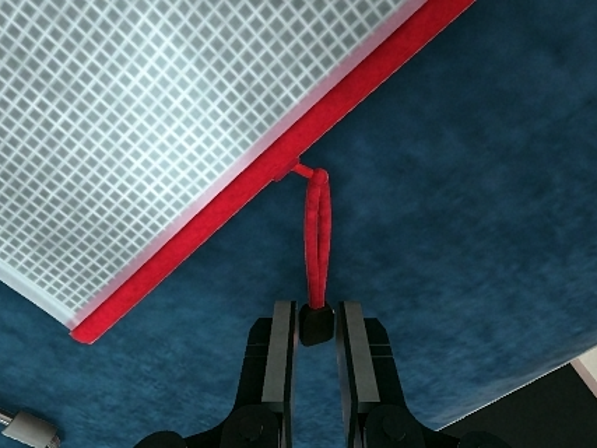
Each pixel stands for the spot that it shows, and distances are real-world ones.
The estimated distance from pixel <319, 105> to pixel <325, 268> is 5.0 centimetres.
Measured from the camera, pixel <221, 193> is 9.6 centimetres away.
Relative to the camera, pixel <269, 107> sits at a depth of 8.8 centimetres.
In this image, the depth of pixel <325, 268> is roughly 11.3 centimetres.
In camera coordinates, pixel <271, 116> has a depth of 8.9 centimetres.
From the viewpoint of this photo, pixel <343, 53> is 8.2 centimetres away.
